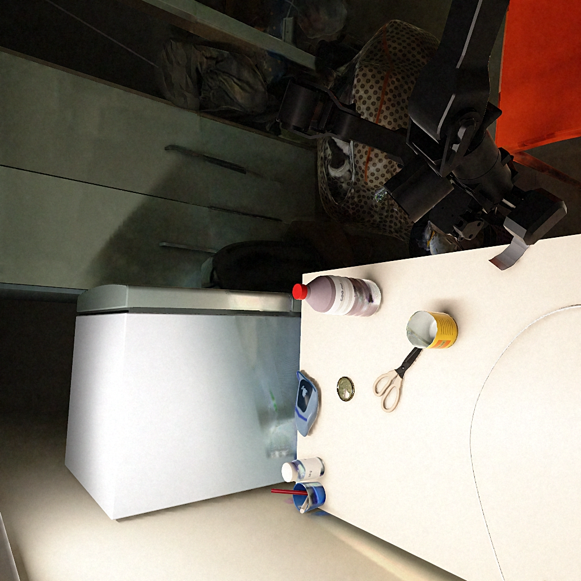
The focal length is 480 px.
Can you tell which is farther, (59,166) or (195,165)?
(195,165)

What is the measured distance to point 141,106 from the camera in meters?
1.853

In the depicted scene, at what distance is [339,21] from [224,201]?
1065mm

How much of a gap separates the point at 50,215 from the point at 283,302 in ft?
3.123

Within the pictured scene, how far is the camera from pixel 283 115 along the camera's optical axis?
781mm

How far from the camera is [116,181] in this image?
177.9cm

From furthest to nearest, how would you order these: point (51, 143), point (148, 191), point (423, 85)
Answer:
1. point (148, 191)
2. point (51, 143)
3. point (423, 85)

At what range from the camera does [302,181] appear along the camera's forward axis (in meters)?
2.296

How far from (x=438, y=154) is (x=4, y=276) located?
1.497 m

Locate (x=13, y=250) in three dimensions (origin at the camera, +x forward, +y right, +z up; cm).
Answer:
(156.9, -90.9, 13.1)

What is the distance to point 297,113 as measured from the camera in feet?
2.537

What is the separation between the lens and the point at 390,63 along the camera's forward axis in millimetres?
1521

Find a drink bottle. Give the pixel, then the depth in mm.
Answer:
[352,303], 929 mm

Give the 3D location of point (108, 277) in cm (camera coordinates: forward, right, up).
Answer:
(174.0, -66.3, 4.8)

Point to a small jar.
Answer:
(310, 467)

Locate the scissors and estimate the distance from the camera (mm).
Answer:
[399, 371], 915 mm

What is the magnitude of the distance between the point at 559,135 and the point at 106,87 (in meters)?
1.529

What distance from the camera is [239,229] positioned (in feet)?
6.804

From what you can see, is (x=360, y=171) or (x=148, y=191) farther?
(x=148, y=191)

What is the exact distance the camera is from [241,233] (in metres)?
2.078
